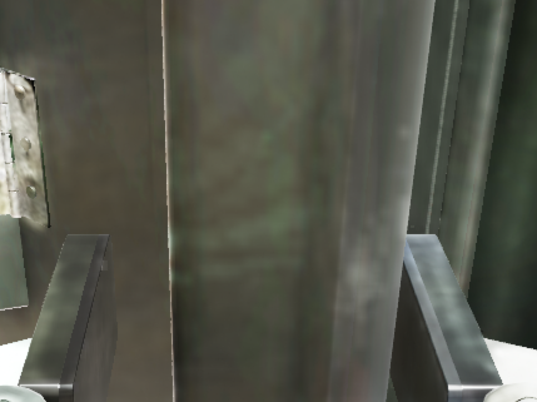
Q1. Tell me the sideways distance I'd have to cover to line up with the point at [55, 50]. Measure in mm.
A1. 43 left

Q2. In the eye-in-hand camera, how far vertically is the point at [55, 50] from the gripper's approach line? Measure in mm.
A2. 19 up

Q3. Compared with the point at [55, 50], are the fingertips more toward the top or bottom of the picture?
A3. bottom

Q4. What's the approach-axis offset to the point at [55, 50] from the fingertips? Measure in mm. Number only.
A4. 67

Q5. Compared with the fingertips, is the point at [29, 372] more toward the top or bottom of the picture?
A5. bottom

